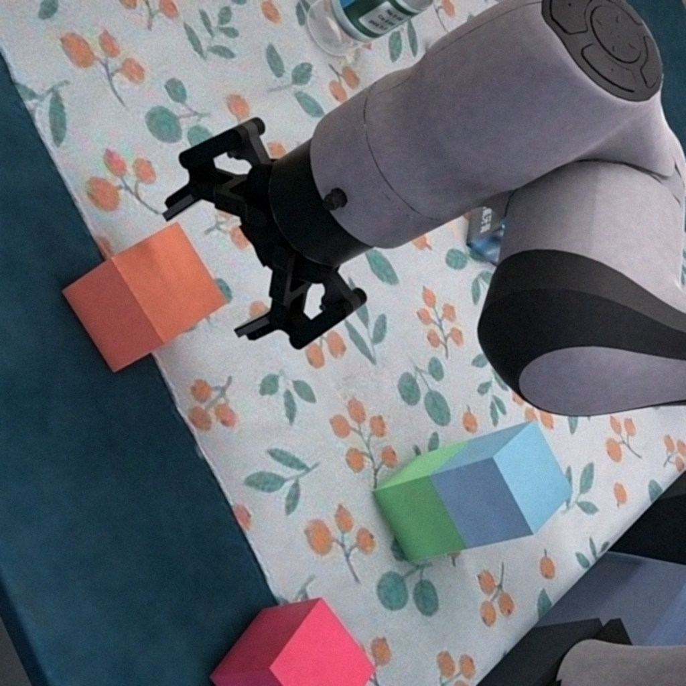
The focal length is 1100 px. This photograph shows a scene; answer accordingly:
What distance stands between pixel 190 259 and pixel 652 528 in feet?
2.955

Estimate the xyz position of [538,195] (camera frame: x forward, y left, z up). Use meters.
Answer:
(0.574, -0.102, 0.077)

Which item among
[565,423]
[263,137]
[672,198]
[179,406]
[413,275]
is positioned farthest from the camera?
[565,423]

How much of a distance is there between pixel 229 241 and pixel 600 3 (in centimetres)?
46.2

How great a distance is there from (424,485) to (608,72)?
47.1 centimetres

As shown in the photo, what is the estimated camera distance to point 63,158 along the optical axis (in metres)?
0.837

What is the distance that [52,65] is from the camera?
85.6 centimetres

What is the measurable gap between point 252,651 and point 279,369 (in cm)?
24.2

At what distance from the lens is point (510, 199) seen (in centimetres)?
60.7

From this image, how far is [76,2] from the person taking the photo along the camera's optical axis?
892 mm

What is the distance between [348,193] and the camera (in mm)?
600

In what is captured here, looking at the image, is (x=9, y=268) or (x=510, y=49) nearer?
(x=510, y=49)

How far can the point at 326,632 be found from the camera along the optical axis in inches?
30.68

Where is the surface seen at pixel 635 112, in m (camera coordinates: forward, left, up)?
(0.523, -0.139, 0.109)

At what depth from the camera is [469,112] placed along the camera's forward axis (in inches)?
21.05

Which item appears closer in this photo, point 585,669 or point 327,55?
point 585,669

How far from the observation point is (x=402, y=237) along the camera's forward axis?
620 mm
